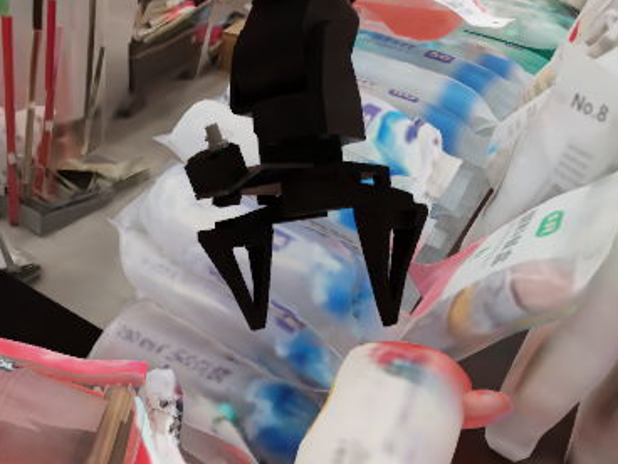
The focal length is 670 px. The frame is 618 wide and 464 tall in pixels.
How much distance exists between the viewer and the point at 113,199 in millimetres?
2042

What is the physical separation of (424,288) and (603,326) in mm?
173

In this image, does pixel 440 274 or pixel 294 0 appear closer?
pixel 294 0

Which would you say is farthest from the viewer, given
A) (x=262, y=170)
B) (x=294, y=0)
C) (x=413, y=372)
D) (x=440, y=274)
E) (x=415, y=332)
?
(x=440, y=274)

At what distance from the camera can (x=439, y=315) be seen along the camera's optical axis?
51.1 cm

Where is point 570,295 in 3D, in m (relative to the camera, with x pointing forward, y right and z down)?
(0.418, 0.156, 0.037)

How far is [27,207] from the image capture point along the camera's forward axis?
1.84m

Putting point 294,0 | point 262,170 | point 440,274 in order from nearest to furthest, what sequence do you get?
point 262,170
point 294,0
point 440,274

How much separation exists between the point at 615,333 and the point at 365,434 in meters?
0.17

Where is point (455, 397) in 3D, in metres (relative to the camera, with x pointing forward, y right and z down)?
(0.471, 0.098, 0.111)

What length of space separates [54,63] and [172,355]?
1.43m

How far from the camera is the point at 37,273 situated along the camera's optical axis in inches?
67.58

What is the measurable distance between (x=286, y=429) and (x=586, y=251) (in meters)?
0.30

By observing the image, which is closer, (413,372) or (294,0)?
(294,0)

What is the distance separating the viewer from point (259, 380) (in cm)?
60.4

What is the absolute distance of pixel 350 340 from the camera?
1.788 ft

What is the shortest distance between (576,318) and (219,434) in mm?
321

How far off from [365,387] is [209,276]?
7.24 inches

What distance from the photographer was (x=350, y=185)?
1.314 feet

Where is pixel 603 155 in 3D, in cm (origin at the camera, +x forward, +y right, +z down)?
(55.9, 23.9, -6.3)

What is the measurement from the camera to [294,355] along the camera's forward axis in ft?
1.89

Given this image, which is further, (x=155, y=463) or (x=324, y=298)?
(x=324, y=298)

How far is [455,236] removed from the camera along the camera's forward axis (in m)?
0.83
